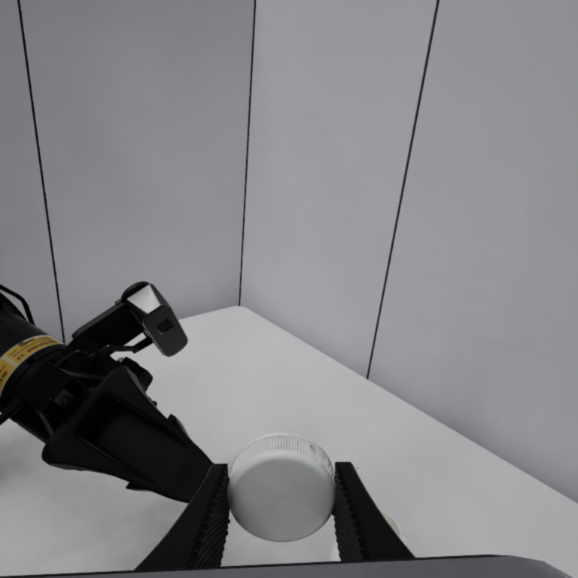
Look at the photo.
**Question:** How far back from the lens is the bottle cap?
**Answer:** 13.0 centimetres

**Question:** gripper aperture needed for the bottle cap?
**Answer:** 3.8 centimetres

